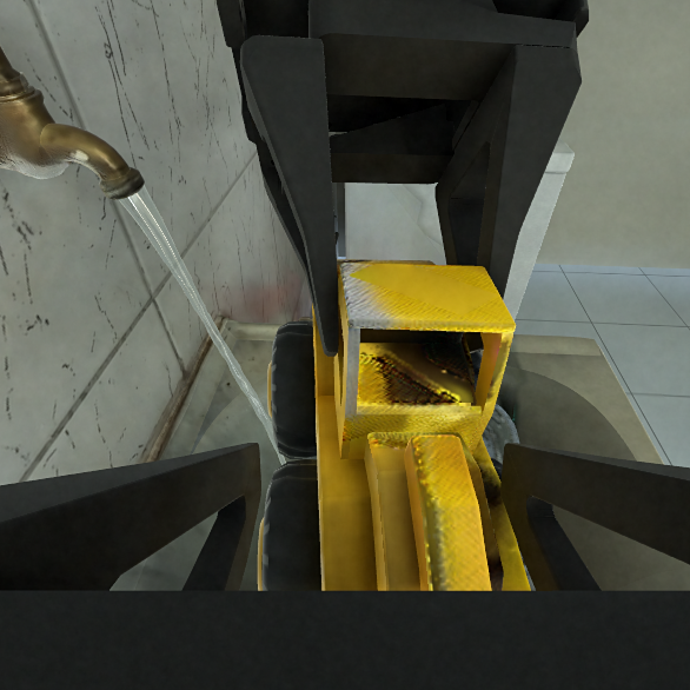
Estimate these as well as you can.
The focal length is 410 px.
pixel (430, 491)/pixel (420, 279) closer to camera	Pixel (430, 491)
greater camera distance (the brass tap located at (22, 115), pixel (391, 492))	The brass tap located at (22, 115)
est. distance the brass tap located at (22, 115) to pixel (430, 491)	23.7 centimeters
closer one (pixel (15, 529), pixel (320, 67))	Pixel (15, 529)
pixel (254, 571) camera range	50.4 centimeters
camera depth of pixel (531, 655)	2.1 centimeters
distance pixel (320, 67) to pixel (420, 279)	5.7 centimeters
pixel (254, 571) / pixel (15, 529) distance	54.6 centimeters
